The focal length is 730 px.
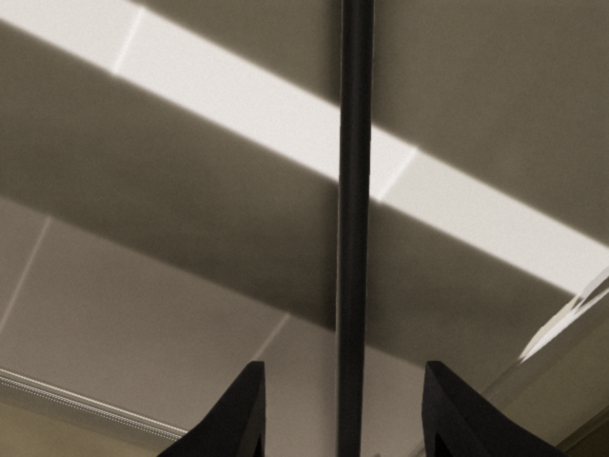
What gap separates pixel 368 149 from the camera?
14.0 centimetres

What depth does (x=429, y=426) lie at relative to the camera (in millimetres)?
144

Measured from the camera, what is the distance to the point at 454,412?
0.399ft

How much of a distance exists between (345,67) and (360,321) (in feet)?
0.203

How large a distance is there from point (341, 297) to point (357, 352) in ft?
0.058

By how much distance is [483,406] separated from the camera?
0.121 meters

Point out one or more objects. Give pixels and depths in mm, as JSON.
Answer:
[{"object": "black chopstick", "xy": [347, 278], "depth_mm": 158}]

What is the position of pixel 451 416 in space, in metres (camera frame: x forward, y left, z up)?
(0.124, -0.025, -0.032)

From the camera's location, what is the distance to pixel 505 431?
0.110 meters

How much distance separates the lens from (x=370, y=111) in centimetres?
13.6

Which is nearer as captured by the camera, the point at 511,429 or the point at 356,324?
the point at 511,429

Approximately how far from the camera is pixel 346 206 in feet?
0.482

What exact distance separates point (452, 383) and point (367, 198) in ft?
0.130

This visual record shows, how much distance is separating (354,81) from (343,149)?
1.5 centimetres

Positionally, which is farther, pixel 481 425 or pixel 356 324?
pixel 356 324

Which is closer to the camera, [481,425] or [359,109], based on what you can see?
[481,425]

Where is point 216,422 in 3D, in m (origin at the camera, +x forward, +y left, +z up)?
(0.114, 0.014, -0.030)

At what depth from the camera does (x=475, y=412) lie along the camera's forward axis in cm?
11.8
